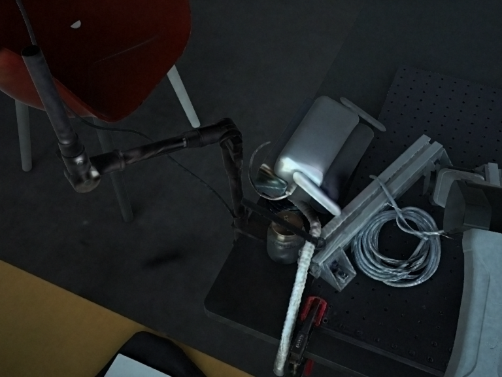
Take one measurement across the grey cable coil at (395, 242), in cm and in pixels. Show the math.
Physical size ≈ 12.4 cm
Edge pixels: (367, 222), (435, 271)
Apparent size = √((435 - 367)² + (271 - 222)²) = 84 px
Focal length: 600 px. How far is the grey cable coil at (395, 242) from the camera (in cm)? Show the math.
Distance = focal length · physical size / apparent size = 600 · 12.4 / 84 = 88.6 cm
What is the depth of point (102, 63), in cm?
183.8
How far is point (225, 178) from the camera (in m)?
2.083
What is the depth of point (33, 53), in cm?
55.9
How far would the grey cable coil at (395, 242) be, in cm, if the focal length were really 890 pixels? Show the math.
Distance = focal length · physical size / apparent size = 890 · 12.4 / 84 = 131.4 cm
